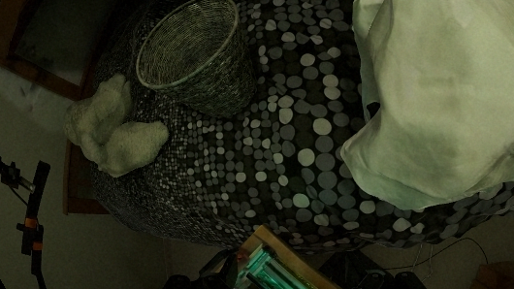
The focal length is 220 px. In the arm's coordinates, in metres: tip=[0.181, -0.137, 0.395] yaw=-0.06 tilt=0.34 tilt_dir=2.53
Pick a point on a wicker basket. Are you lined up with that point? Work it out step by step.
Wicker basket: pixel (186, 90)
Where the gripper would land: (331, 210)
Offset right in the image ≈ -0.255 m
Offset up in the image ≈ 0.248 m
Image right, in the arm's axes = (cos(yaw), sin(yaw)) = (cos(-0.06), sin(-0.06)) = (0.998, -0.060)
Image up, in the arm's axes = (-sin(yaw), cos(yaw)) = (0.060, 0.998)
Move = offset right × image right + offset up × image up = -0.255 × (0.998, -0.060) + 0.248 × (0.060, 0.998) = (-0.240, 0.263) m
New position = tip + move = (0.181, -0.137) + (-0.240, 0.263) = (-0.059, 0.126) m
Length of the move = √((-0.240)² + 0.263²) = 0.356 m
Lined up (within 0.02 m)? 0.356 ≥ 0.02, so no
